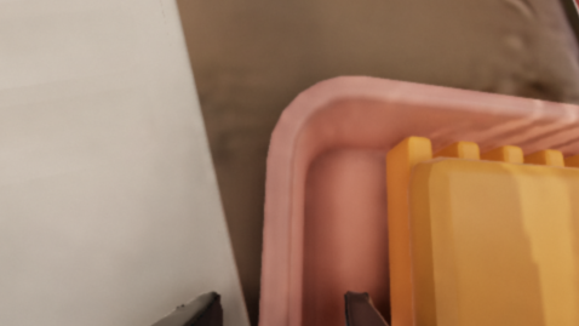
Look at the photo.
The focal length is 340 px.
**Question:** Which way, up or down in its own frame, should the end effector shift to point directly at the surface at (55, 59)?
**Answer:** Up

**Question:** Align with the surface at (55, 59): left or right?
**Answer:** Left

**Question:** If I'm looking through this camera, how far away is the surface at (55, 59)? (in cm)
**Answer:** 8.4 cm

